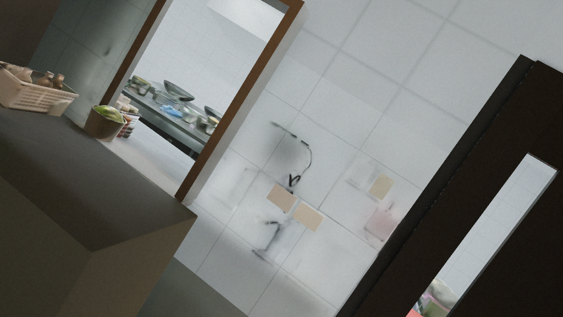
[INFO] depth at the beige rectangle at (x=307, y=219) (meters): 1.47
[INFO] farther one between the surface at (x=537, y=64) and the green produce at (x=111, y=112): green produce at (x=111, y=112)
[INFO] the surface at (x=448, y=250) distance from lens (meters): 1.34
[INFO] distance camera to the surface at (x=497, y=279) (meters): 1.30
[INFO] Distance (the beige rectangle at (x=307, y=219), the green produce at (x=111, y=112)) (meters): 1.00
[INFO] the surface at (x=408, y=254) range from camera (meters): 1.37
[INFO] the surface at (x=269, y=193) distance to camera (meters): 1.52
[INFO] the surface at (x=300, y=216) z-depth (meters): 1.48
